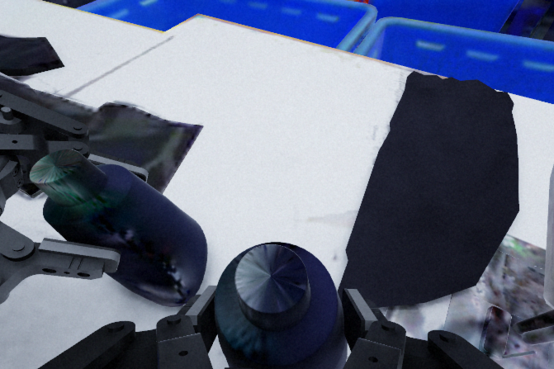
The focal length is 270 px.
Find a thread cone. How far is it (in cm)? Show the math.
Pixel: (139, 213)
Edges: (36, 163), (202, 283)
Apparent span = sqrt((202 - 36)^2 + (283 - 163)^2) = 205 px
True span ≈ 13.5 cm
Distance from the camera = focal length * true span / apparent span = 270 * 13.5 / 205 = 17.8 cm
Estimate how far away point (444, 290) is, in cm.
23.0
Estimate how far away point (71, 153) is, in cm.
13.7
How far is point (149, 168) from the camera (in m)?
0.329
